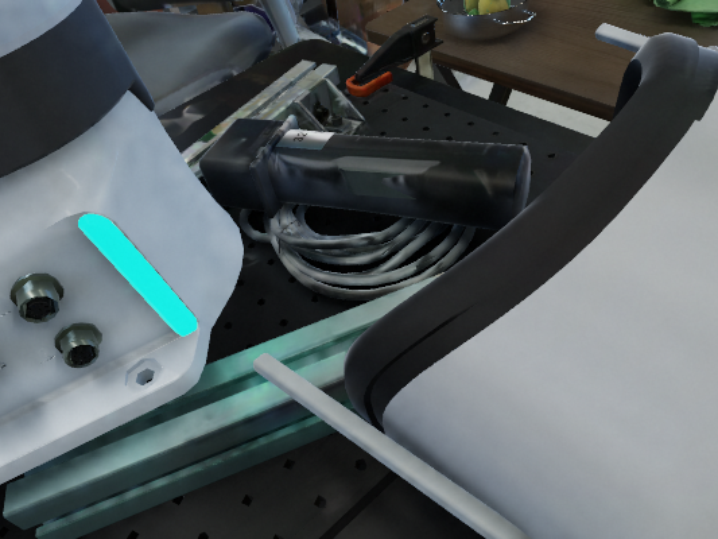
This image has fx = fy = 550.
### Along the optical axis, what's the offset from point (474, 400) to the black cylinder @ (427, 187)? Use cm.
18.3

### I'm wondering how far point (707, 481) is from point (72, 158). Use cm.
21.3

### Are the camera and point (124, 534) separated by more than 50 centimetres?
No.

